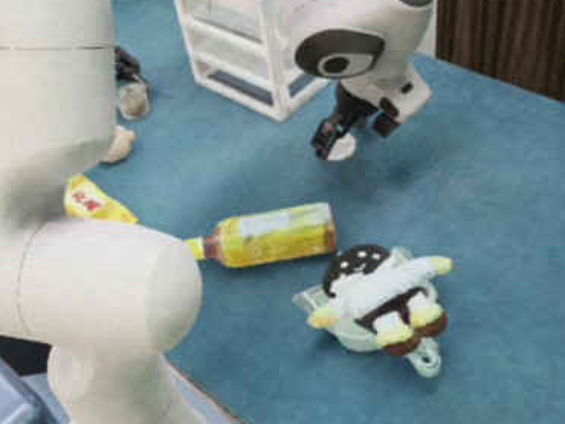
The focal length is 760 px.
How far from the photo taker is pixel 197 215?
3.795ft

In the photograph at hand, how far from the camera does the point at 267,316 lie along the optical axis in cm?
100.7

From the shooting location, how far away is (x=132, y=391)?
689 millimetres

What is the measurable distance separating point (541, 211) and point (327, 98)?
41.8 centimetres

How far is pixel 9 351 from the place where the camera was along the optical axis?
1225mm

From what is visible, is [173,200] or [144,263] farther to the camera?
[173,200]

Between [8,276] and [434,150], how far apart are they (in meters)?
0.762

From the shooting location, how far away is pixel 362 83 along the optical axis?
1026mm

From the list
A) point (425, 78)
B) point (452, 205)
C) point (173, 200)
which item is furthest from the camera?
point (425, 78)

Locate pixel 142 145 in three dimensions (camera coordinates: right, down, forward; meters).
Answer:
(-0.240, -0.114, 1.293)

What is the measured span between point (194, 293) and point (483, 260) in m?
0.543

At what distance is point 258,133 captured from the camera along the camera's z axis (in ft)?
4.174

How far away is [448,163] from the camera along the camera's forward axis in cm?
116.1

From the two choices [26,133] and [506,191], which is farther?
[506,191]

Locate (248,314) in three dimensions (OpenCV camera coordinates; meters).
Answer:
(-0.046, 0.138, 1.013)

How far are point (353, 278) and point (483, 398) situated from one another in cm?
20.4

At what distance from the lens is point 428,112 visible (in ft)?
4.101
